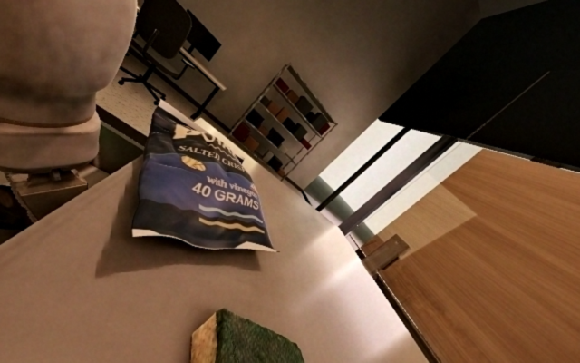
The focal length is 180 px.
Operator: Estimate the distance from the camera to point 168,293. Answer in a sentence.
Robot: It's roughly 4.7 inches from the lens.
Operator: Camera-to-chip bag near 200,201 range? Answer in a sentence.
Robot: That's 6.1 inches.
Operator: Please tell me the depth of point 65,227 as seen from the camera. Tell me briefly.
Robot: Approximately 4.1 inches.
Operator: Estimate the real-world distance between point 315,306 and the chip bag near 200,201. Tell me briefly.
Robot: 7.6 inches
